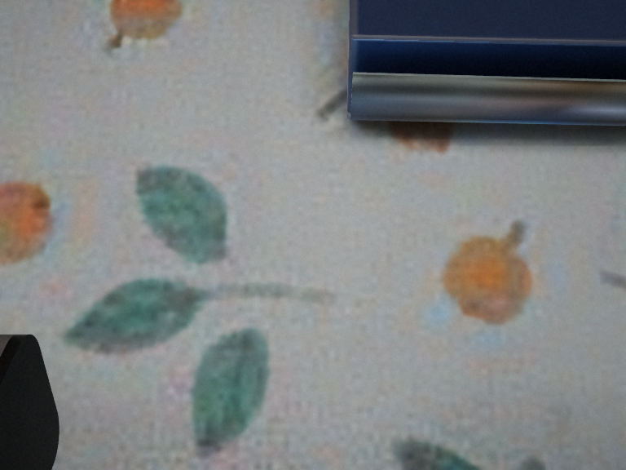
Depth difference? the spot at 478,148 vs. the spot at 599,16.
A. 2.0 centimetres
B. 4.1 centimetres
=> B
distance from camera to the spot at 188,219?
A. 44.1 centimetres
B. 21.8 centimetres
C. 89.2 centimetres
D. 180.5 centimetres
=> B
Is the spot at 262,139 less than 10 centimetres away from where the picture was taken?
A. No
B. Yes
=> A
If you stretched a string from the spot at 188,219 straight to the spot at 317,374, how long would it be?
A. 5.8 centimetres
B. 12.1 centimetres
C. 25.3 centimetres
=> A
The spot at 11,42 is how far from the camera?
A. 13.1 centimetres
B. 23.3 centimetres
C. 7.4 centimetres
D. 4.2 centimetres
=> B
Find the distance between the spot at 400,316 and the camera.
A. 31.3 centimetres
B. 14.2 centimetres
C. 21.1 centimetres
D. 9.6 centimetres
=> C
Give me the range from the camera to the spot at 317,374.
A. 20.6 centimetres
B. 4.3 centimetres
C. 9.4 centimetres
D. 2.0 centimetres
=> A
